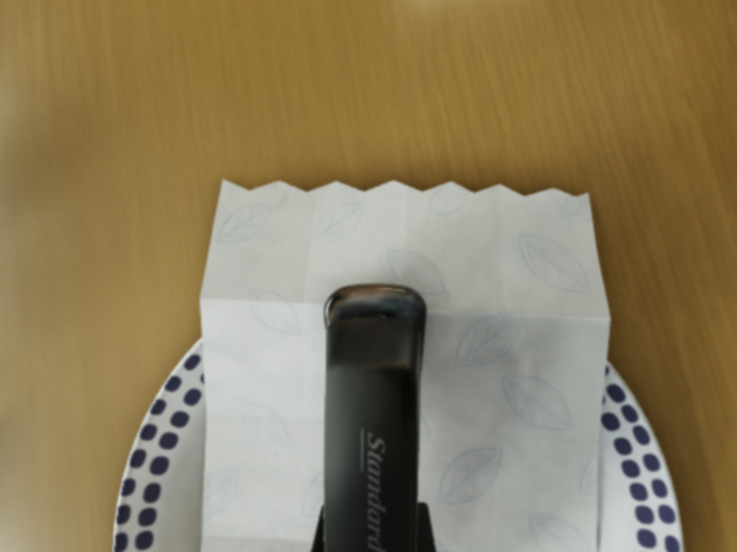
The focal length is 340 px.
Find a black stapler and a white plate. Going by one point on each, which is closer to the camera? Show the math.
Black stapler: at (362, 468), depth ≈ 9.8 cm
White plate: at (172, 473), depth ≈ 17.0 cm
Depths: 9.8 < 17.0
Closer to the camera: black stapler
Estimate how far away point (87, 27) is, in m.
0.209
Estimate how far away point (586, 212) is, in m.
0.173
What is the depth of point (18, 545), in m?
0.180
